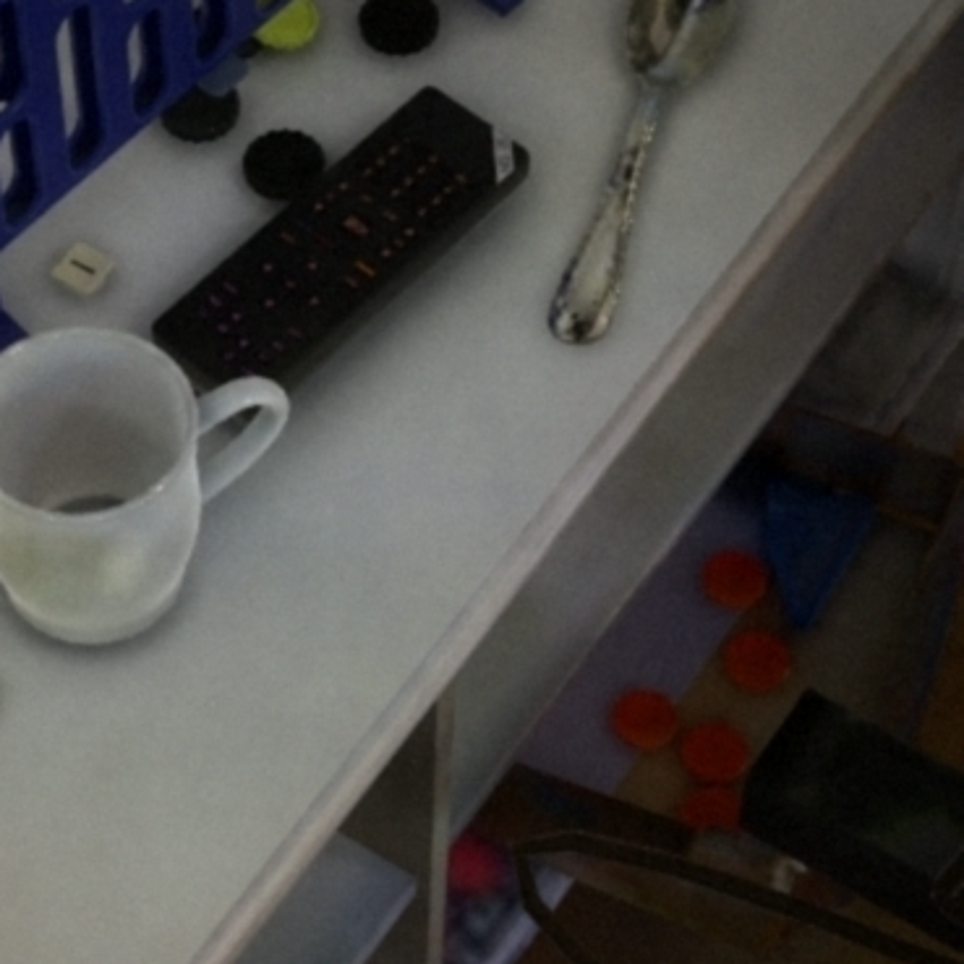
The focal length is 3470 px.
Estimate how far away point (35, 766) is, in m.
1.233
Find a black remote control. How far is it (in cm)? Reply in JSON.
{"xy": [314, 278], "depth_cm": 130.8}
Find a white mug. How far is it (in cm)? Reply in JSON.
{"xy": [118, 539], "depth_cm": 118.5}
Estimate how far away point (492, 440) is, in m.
1.296
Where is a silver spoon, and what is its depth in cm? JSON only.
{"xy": [659, 35], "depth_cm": 139.2}
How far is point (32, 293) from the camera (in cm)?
134.5
